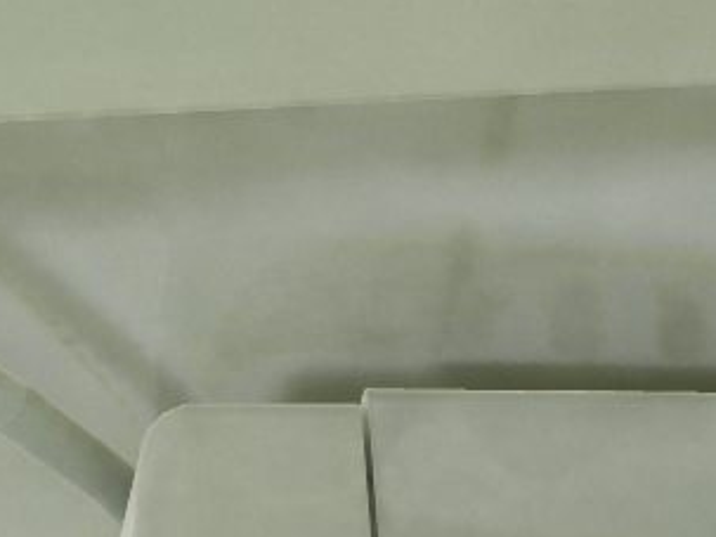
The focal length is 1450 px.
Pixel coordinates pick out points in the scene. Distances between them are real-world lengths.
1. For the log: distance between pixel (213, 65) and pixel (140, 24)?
0.2 inches
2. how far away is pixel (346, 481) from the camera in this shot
6.3 inches
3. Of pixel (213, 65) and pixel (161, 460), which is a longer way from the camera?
pixel (161, 460)
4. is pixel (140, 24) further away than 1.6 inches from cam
yes
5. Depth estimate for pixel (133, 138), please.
7.2 inches
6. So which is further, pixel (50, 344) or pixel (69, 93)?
pixel (50, 344)
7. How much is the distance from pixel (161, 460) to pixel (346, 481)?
0.8 inches
